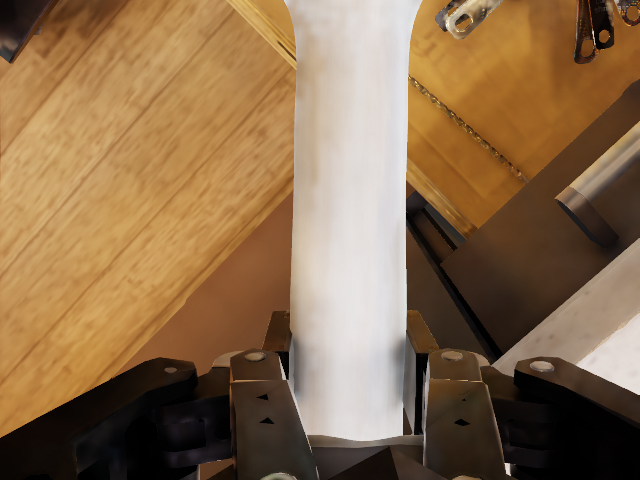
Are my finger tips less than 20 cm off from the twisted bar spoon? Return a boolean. False
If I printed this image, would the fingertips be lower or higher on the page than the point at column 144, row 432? In the image, the fingertips appear higher than the point at column 144, row 432.
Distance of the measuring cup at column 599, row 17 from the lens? About 43.2 cm from the camera.
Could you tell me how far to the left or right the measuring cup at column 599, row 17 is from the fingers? Maybe 19.3 cm right.
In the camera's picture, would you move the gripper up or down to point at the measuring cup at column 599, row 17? It has to go up to point at the measuring cup at column 599, row 17.
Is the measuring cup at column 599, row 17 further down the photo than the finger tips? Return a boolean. False.
